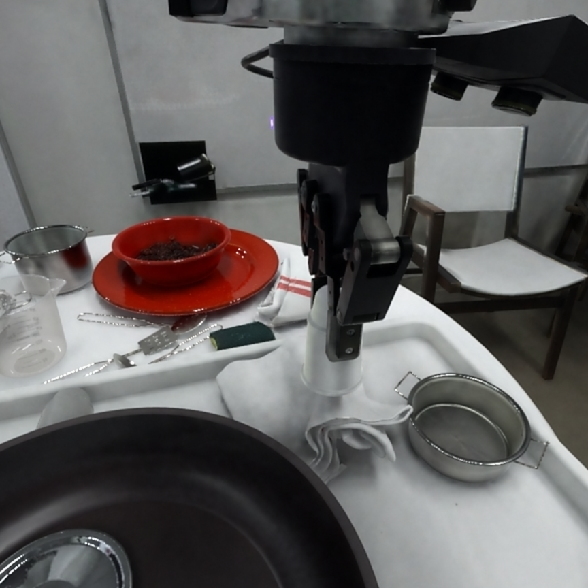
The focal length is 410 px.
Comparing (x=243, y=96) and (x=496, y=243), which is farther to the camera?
(x=496, y=243)

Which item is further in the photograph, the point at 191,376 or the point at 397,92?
the point at 191,376

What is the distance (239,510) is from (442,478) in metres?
0.163

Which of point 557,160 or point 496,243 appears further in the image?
point 557,160

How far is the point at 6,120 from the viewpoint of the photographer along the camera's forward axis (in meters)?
1.239

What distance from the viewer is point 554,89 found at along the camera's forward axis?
0.172 m

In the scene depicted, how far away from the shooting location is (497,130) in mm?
1469

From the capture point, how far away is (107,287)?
552 millimetres

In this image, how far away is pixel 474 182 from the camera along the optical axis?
151.9 cm

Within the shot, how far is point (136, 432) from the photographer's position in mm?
317

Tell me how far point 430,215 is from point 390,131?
1087 mm

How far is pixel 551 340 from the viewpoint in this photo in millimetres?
1396

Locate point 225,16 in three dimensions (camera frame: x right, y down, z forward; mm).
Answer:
(-30, -123, 188)

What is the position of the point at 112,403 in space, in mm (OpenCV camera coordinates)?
(-173, 105, 399)

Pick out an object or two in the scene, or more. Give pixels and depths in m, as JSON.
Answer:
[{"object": "clear measuring jug", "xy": [30, 334], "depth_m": 0.407}, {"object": "red bowl", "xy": [182, 274], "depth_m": 0.557}, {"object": "armchair", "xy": [476, 155], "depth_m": 1.492}, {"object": "small steel pot", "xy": [461, 435], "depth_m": 0.358}]

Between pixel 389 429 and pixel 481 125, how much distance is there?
5.132ft

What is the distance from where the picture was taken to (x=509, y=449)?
1.127 feet

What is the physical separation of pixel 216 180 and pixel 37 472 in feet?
4.130
